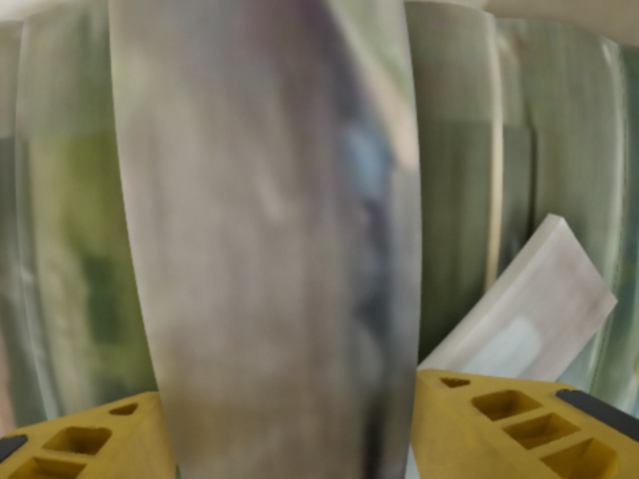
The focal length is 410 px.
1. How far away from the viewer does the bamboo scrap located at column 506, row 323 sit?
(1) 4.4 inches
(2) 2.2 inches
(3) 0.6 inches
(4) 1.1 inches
1
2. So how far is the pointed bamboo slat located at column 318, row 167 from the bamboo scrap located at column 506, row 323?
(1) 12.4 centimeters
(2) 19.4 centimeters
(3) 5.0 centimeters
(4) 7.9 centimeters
4
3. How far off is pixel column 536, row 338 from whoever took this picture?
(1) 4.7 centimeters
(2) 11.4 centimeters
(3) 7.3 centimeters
2
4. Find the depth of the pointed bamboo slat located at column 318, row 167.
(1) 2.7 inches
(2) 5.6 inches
1
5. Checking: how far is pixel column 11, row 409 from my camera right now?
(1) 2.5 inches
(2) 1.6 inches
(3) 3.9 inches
3
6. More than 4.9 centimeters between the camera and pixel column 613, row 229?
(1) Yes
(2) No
1
